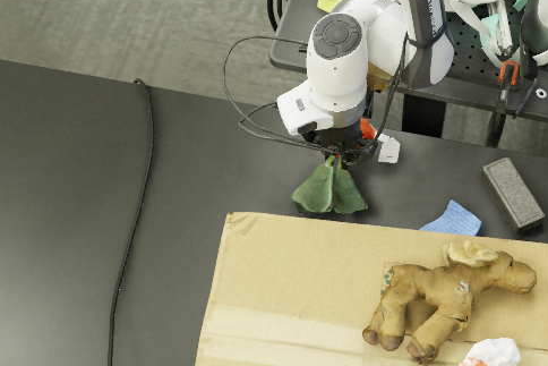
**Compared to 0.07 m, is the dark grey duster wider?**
nope

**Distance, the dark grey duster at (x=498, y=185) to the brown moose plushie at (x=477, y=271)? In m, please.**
approximately 0.40 m

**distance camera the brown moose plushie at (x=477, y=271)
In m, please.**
approximately 1.24 m

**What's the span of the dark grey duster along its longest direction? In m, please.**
approximately 0.13 m

